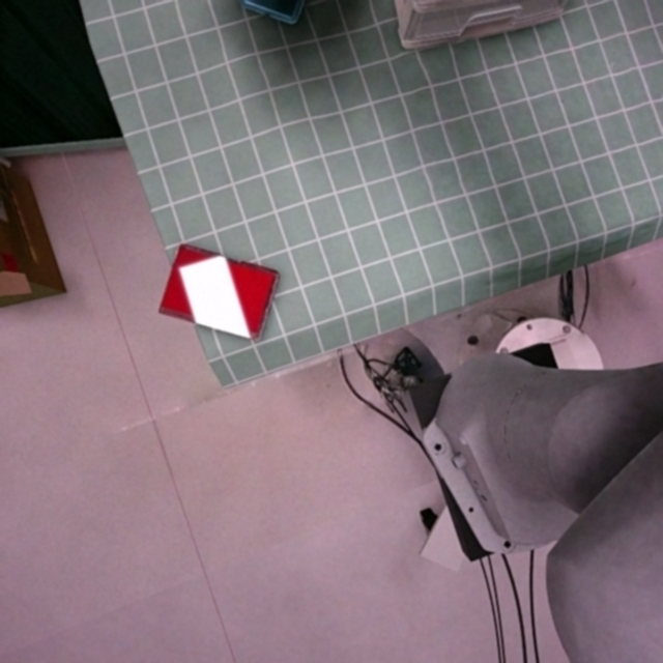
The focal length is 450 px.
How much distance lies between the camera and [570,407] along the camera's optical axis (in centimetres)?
30.1

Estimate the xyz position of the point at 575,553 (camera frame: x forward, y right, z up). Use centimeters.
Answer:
(18.2, 9.9, -9.0)

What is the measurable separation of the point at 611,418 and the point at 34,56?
3.678 feet

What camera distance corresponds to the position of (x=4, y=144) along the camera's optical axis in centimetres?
115.7

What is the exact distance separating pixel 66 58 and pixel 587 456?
1.103m

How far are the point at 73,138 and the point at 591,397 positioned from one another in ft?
4.381

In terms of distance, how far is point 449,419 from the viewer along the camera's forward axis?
47.3cm

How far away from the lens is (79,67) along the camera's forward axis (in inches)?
36.14

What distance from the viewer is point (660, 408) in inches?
10.43

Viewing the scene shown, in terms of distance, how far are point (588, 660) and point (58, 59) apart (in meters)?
1.167

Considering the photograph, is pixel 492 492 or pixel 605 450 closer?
pixel 605 450

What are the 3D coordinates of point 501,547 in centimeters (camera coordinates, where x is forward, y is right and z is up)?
(50.2, 19.1, -24.2)

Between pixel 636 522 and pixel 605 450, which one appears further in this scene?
pixel 605 450

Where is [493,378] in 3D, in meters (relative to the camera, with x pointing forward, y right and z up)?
(0.443, 0.160, -0.047)

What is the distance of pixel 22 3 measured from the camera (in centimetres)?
75.0

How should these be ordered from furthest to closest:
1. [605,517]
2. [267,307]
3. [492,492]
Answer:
[267,307], [492,492], [605,517]

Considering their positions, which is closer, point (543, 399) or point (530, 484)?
point (543, 399)

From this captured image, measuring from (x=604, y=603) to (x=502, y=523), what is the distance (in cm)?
31.2

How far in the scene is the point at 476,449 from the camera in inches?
16.73

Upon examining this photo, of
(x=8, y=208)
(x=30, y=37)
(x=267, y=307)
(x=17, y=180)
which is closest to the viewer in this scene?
(x=267, y=307)

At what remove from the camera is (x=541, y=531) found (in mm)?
437

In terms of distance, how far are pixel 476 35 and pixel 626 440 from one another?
52.3cm

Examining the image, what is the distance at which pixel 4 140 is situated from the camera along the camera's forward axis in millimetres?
1138
